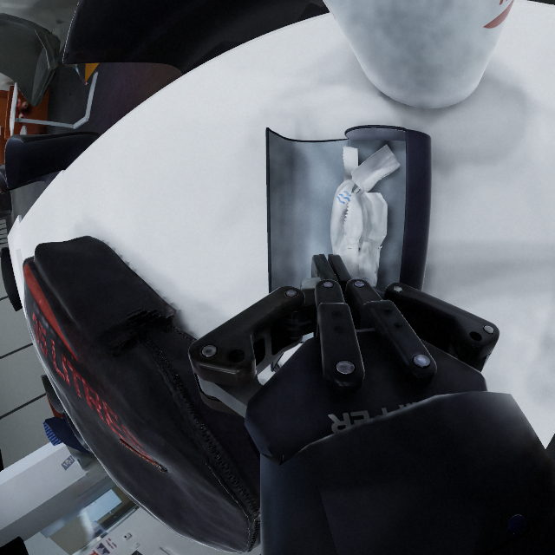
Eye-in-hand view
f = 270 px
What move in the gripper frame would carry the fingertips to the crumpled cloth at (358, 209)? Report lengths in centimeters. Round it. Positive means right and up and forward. [2, 4, 1]
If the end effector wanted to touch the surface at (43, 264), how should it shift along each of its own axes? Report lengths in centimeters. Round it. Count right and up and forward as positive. [-34, -4, 10]
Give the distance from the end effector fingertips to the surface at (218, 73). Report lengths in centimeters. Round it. 21
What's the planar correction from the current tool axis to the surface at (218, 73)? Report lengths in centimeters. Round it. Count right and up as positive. [-8, 15]
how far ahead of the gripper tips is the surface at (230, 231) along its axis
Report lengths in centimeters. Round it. 8
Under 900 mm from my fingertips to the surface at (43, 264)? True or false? True
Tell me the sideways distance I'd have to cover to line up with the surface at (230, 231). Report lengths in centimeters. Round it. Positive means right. -7
